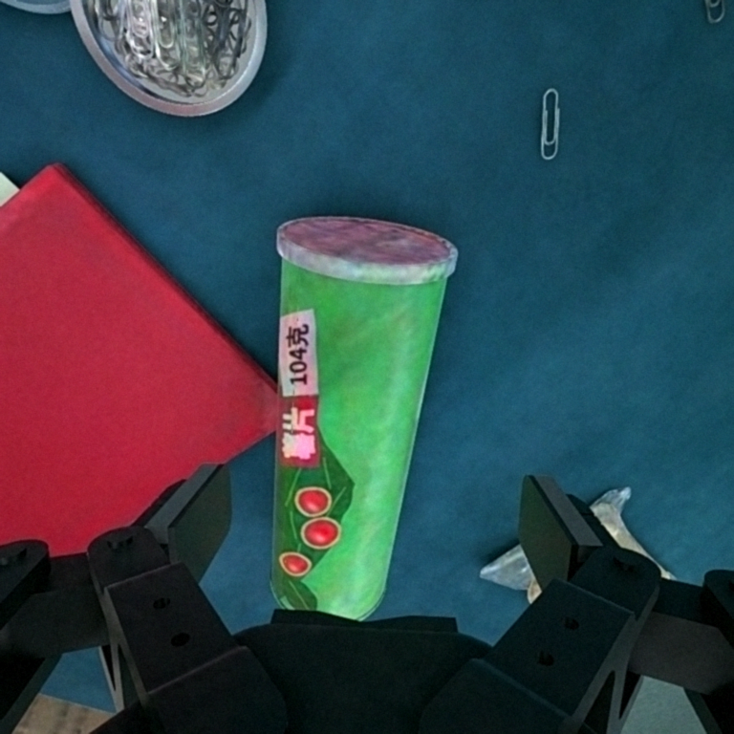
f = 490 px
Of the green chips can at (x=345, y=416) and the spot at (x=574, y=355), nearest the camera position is the green chips can at (x=345, y=416).
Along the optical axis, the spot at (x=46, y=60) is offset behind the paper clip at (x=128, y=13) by 0.025m.
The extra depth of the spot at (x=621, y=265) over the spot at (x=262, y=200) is 0.036m.
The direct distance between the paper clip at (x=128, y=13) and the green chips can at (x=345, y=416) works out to 0.155m.
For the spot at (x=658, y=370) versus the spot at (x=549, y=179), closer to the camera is the spot at (x=549, y=179).
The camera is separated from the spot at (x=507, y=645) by 0.068m.
